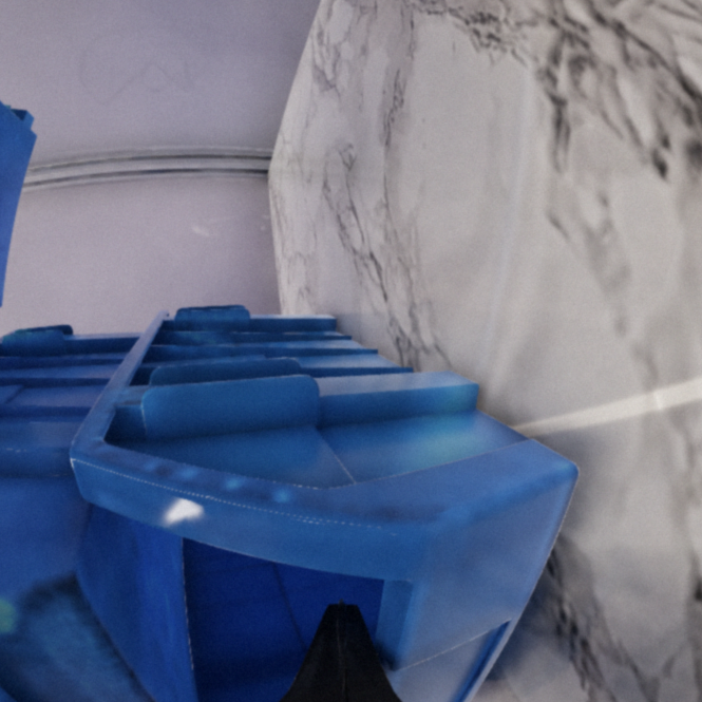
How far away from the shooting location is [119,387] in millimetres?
90

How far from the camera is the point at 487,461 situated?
6.2 centimetres

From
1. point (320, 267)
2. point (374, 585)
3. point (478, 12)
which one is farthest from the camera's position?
point (320, 267)

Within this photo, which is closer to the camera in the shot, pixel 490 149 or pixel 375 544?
pixel 375 544

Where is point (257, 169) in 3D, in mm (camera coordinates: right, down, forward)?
(-130, -255, 481)

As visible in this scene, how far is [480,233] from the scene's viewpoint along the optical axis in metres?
0.115

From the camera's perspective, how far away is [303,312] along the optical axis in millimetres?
319

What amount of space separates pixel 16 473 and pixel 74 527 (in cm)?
3.2

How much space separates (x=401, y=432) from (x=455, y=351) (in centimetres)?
4.5

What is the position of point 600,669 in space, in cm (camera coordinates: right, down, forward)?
(7.1, 8.9, 6.3)

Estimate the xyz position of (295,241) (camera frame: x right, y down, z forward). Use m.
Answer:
(-0.050, -0.100, 0.334)

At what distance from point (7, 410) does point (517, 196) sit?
0.184 metres

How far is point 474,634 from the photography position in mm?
63

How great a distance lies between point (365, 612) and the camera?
0.166m

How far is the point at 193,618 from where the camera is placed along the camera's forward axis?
0.503ft

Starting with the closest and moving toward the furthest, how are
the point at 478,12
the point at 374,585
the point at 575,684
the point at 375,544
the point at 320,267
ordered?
the point at 375,544
the point at 575,684
the point at 478,12
the point at 374,585
the point at 320,267

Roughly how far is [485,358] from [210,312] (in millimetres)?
155

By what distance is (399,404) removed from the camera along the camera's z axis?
0.109 metres

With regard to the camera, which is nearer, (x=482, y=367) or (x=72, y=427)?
(x=72, y=427)

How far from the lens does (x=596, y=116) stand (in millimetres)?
67

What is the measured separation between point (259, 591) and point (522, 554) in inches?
6.86

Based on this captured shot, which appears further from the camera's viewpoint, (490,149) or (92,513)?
(490,149)

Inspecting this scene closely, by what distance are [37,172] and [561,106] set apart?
582 mm
